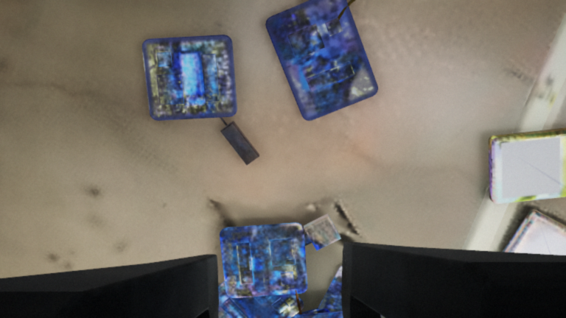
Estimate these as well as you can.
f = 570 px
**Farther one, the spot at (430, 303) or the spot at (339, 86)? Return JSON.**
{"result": "spot at (339, 86)"}

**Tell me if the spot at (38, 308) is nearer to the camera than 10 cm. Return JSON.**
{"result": true}

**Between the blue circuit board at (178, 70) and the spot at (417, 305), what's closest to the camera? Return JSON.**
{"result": "spot at (417, 305)"}

